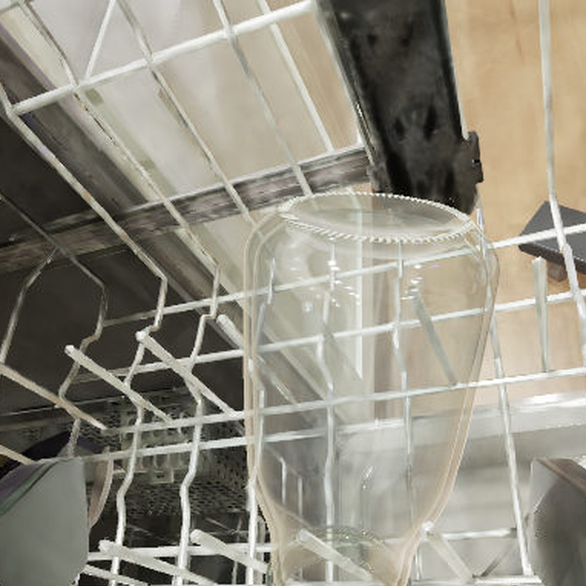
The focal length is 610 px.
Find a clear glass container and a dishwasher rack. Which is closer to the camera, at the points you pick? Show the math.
Clear glass container: pixel (335, 482), depth: about 17.9 cm
Dishwasher rack: pixel (413, 59), depth: about 27.1 cm
Compare the depths: 17.9 < 27.1
Answer: clear glass container
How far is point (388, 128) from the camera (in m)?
0.304
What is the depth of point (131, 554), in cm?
24.3
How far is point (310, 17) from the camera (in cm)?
87.7
